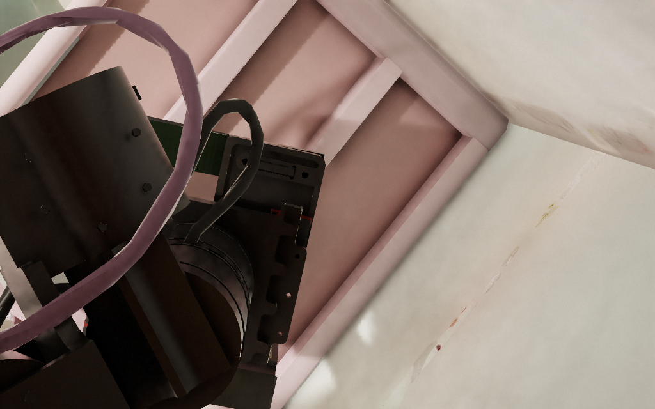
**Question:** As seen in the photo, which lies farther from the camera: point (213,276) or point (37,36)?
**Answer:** point (37,36)

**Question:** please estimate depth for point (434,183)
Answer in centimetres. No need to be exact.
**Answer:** 56

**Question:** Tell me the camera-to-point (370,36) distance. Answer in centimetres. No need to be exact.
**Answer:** 53

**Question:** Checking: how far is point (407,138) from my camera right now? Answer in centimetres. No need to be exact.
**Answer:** 56

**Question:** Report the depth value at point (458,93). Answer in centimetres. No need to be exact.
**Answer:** 55

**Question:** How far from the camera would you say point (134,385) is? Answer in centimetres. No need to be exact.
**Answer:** 33

